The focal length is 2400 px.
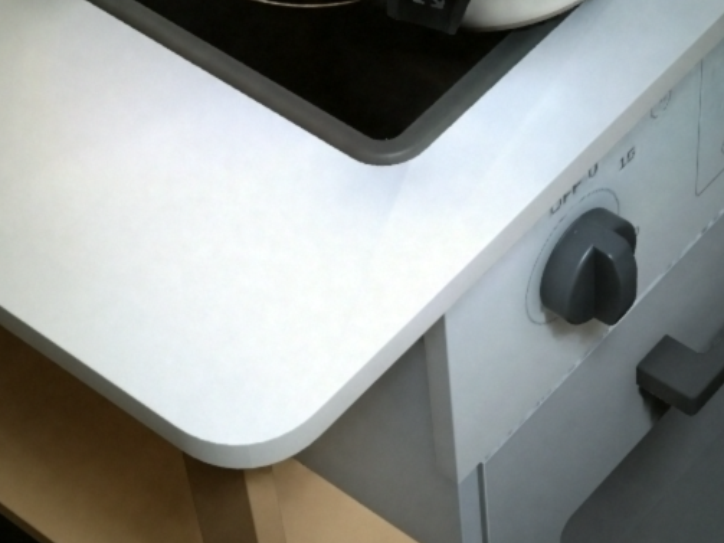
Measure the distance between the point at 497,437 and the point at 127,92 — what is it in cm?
17.9

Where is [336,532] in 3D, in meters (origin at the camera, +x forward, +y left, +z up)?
(0.904, 0.010, -0.098)

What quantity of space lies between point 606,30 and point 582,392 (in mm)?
155

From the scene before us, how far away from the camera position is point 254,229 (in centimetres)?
75.4

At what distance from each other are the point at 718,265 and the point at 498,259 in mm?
186

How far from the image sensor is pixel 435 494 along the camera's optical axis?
861mm

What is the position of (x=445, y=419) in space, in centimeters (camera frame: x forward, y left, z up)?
(81.4, -2.8, -5.0)

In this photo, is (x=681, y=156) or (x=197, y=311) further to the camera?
(x=681, y=156)

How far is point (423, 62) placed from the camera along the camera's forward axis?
31.09 inches

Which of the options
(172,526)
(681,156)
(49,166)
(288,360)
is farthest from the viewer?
(172,526)

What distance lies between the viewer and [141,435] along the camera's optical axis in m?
0.940

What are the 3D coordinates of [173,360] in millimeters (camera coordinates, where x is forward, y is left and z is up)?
(724, 57, -27)

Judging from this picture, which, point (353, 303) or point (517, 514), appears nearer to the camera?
point (353, 303)

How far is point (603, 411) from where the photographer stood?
915 mm

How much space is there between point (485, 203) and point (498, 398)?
10.1 centimetres

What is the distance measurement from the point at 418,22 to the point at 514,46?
50 mm

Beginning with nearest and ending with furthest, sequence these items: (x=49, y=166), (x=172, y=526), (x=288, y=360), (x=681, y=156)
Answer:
1. (x=288, y=360)
2. (x=49, y=166)
3. (x=681, y=156)
4. (x=172, y=526)

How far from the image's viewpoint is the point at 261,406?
711 millimetres

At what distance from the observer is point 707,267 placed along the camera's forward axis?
92.7cm

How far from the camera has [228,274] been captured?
744mm

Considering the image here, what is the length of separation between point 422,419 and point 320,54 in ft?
0.434

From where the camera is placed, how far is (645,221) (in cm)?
85.7
